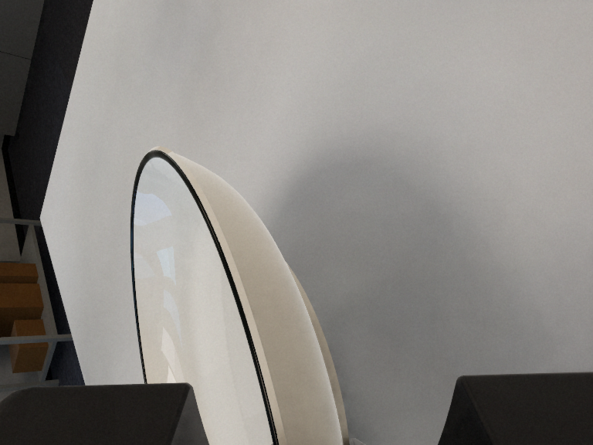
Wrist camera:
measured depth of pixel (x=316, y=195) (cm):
25.1
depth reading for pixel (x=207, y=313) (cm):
22.0
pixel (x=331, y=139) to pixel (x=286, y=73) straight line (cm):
5.9
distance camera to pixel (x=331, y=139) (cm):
24.6
